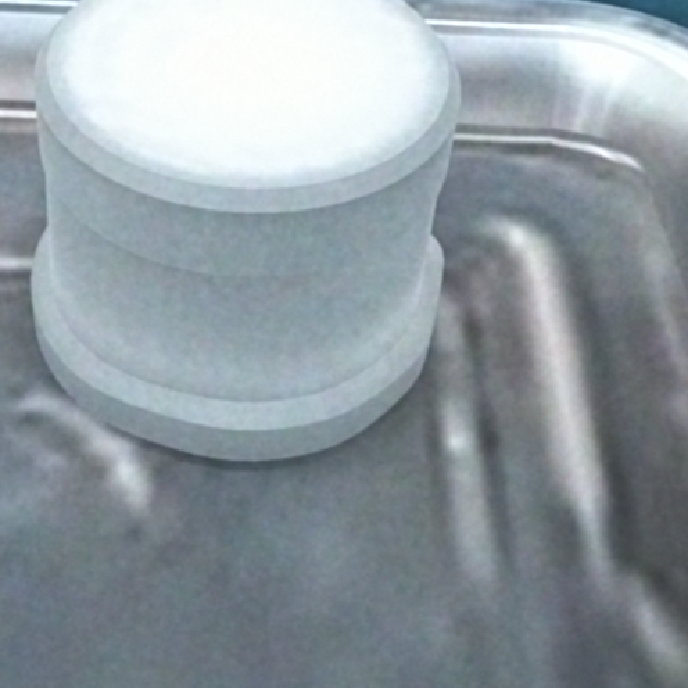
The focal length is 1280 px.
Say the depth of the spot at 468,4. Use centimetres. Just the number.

21.7

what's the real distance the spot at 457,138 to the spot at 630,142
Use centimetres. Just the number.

2.9

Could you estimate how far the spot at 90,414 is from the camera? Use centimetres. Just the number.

17.1

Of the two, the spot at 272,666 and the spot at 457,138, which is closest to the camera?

spot at 272,666

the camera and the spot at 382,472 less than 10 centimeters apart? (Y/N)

N

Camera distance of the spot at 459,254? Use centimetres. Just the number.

20.0

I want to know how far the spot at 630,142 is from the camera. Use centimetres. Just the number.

21.7

